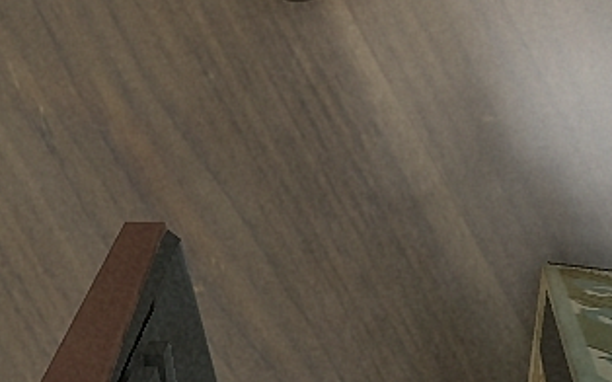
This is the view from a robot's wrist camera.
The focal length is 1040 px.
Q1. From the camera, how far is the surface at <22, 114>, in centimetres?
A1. 32.5 cm or so.

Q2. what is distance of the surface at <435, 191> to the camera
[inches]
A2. 12.1 in or so.

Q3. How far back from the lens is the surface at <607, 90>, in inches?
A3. Estimated at 11.7 in.

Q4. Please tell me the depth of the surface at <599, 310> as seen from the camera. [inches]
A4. 9.7 in from the camera.

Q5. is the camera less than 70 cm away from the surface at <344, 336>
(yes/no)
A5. yes

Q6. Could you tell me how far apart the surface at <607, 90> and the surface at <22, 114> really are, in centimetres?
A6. ~17.3 cm

